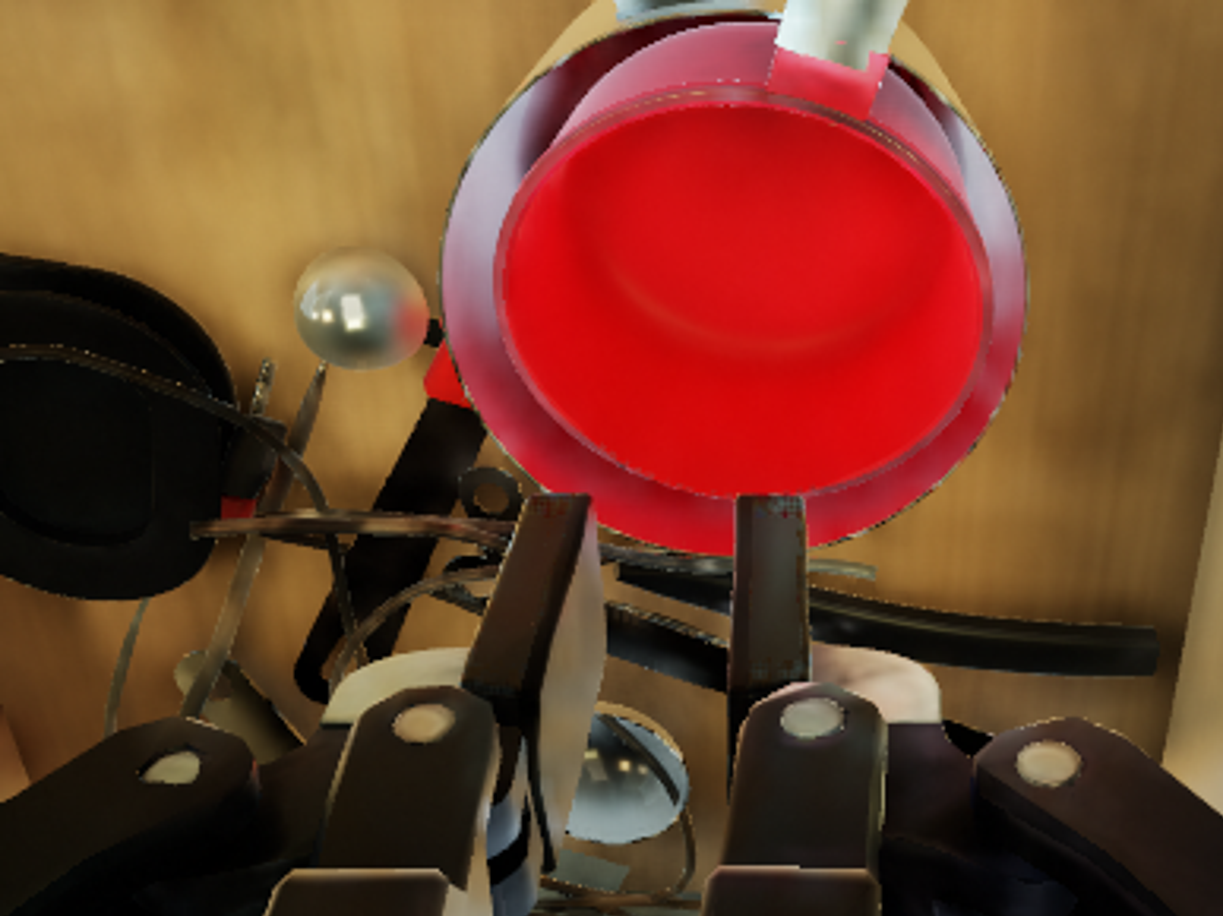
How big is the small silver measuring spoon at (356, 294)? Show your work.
Real size ~ 2.2 cm
Opposite edges: (340, 246), (383, 369)
Size in the image = sqrt((383 - 340)**2 + (369 - 246)**2) = 130 px
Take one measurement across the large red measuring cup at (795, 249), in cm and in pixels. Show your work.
Real size ~ 7.3 cm
Opposite edges: (506, 344), (966, 194)
Size in the image = sqrt((966 - 506)**2 + (344 - 194)**2) = 484 px
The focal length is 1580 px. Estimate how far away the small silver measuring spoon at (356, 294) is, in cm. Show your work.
Depth = focal length * real size / size in the image = 1580 * 2.2 / 130 = 26.7 cm
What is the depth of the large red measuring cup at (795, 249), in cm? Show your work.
Depth = focal length * real size / size in the image = 1580 * 7.3 / 484 = 23.8 cm
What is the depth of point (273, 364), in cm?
27.7
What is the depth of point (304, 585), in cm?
31.0
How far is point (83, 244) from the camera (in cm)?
26.9
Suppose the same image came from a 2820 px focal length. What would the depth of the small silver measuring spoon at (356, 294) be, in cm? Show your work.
Depth = focal length * real size / size in the image = 2820 * 2.2 / 130 = 47.7 cm
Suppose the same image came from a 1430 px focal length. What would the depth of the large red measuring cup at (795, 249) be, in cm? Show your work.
Depth = focal length * real size / size in the image = 1430 * 7.3 / 484 = 21.6 cm
